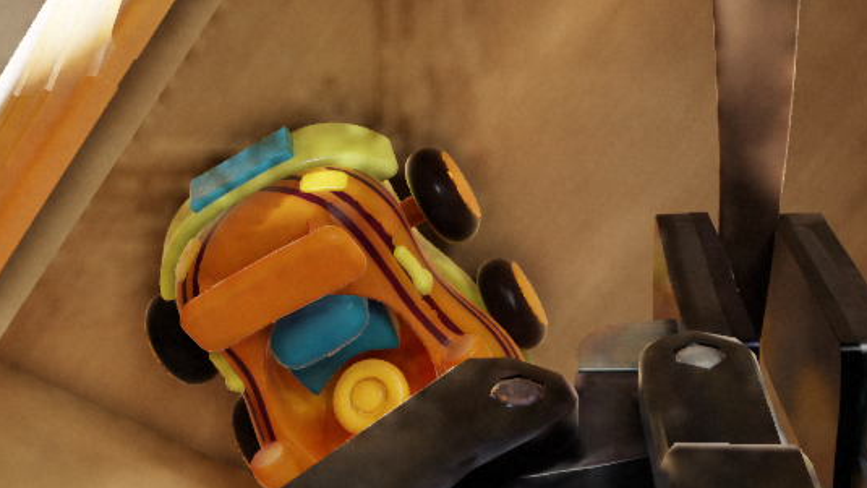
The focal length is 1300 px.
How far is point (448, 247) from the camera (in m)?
0.395
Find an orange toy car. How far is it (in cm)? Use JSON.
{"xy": [323, 282], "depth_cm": 32.4}
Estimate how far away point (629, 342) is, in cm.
14.1
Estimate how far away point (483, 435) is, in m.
0.115
